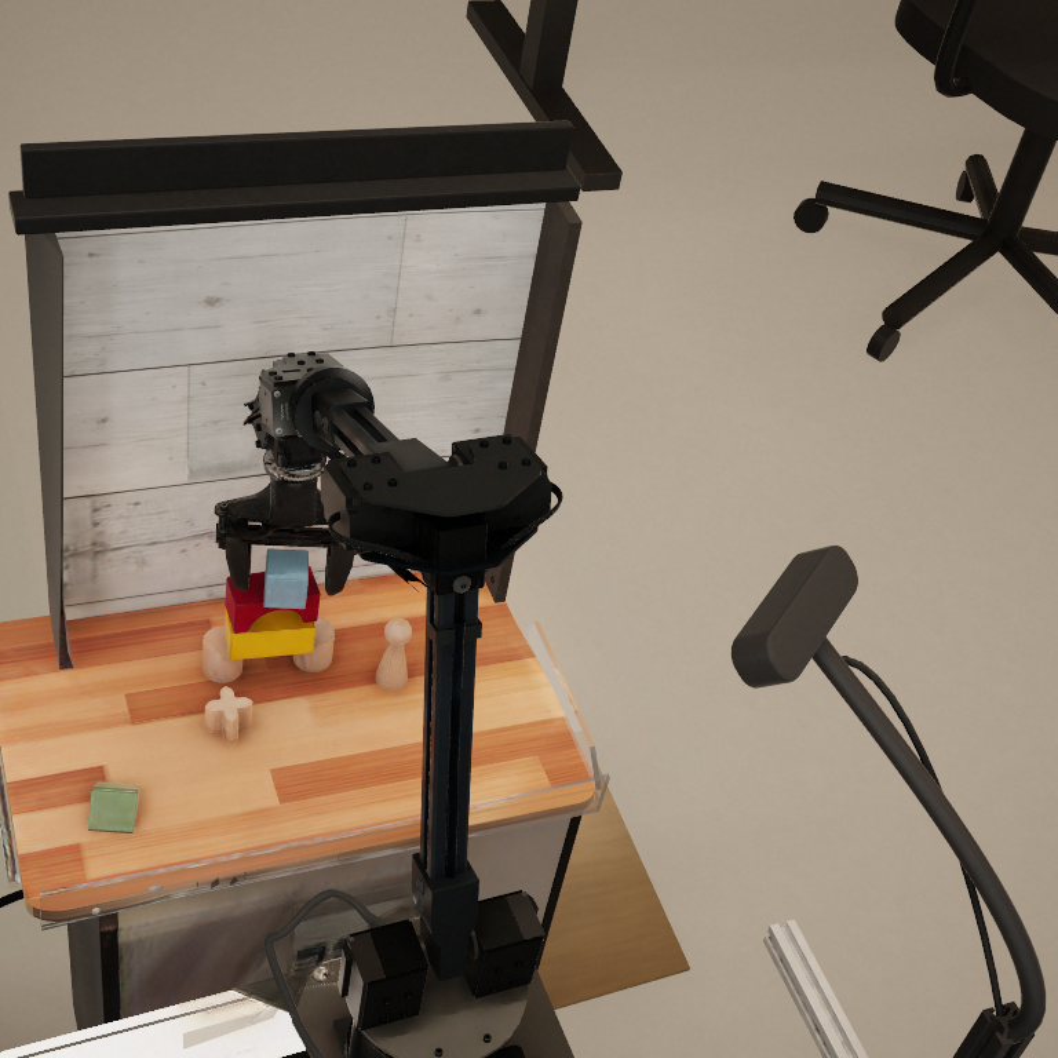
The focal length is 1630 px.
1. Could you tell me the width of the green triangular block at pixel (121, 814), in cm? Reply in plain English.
The span of the green triangular block at pixel (121, 814) from edge to edge is 3.1 cm.
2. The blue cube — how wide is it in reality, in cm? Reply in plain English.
The blue cube has a width of 3.0 cm.
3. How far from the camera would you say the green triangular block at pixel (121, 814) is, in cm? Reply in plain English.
The estimated depth of the green triangular block at pixel (121, 814) from the camera is 108.0 cm.
